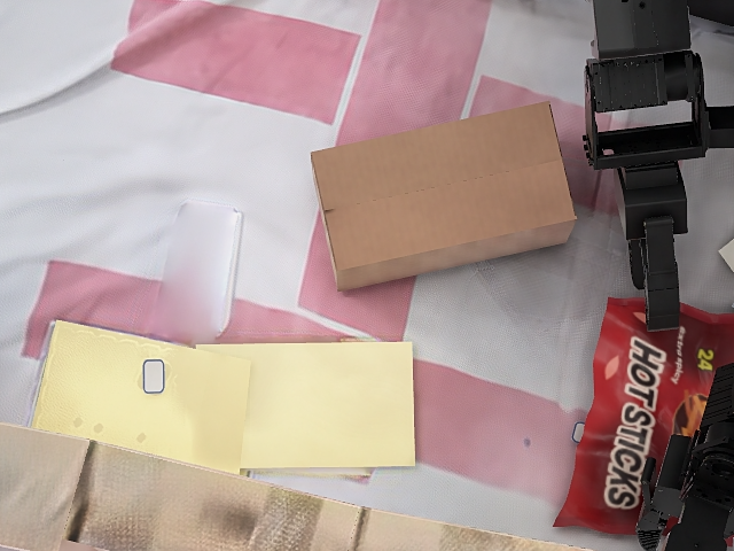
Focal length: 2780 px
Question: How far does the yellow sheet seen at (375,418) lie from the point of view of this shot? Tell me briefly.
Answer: Looks like 8.2 ft.

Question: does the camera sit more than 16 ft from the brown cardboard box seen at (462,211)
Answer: no

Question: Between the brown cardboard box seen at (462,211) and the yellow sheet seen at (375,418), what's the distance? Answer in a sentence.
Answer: I get 0.7 ft.

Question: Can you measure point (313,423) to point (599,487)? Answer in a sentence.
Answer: My estimate is 0.9 ft.

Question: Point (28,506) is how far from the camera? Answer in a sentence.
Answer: That's 6.8 ft.

